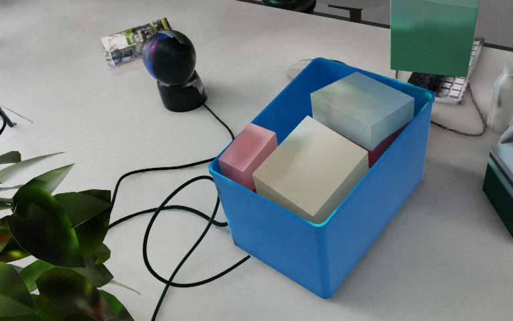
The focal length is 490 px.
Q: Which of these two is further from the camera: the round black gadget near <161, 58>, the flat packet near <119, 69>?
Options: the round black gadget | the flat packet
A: the flat packet
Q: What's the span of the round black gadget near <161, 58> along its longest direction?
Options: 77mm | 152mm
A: 152mm
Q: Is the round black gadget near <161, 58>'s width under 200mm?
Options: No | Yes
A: Yes
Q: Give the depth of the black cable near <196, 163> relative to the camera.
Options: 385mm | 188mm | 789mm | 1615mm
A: 789mm
